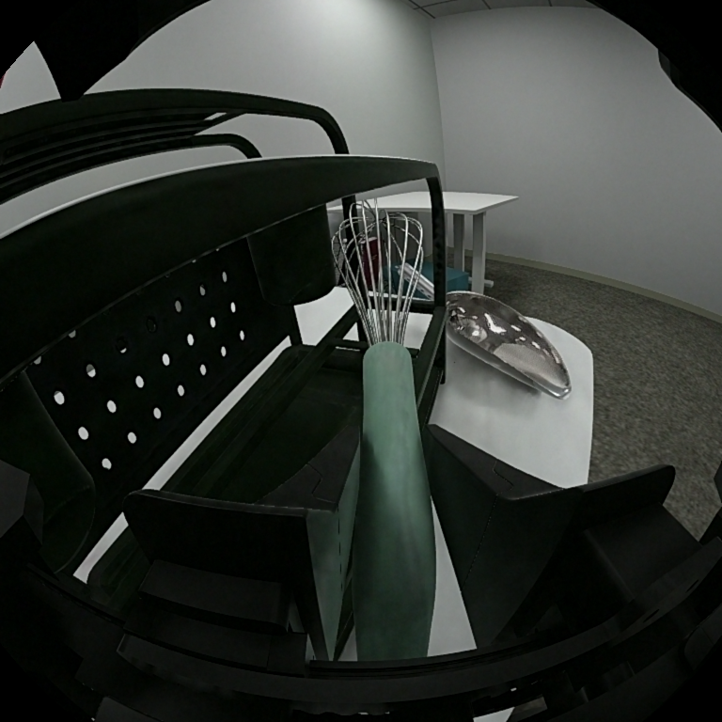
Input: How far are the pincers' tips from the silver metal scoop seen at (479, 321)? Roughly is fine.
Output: 13 inches
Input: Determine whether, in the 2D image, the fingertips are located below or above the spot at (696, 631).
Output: above
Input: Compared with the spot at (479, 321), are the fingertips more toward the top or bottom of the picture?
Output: bottom
